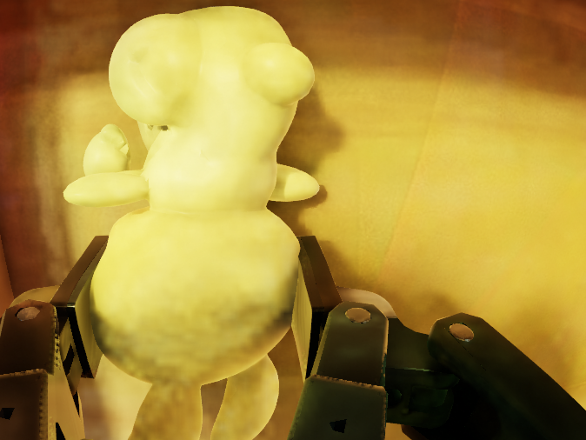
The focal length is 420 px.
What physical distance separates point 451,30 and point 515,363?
0.352ft

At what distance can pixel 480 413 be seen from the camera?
0.230 ft

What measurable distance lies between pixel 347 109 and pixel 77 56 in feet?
0.292

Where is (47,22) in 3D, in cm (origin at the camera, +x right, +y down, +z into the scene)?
(-7.9, -6.6, 11.1)

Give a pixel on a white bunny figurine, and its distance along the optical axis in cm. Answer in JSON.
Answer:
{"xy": [173, 289], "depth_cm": 8.1}

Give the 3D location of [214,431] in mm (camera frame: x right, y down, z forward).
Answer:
(-22, 64, 115)

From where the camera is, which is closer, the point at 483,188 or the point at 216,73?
the point at 216,73

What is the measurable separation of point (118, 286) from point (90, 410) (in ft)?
0.399

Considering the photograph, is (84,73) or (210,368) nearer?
(210,368)

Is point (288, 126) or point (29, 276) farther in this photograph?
point (29, 276)

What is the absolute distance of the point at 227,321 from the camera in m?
0.087

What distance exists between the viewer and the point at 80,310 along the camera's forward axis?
0.080 m

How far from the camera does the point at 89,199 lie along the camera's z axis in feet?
0.255

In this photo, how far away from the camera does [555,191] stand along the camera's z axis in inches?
5.80

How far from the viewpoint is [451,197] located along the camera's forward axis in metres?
0.144

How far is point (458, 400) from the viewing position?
8.1cm

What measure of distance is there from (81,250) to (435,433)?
0.416 ft

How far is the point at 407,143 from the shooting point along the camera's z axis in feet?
0.447
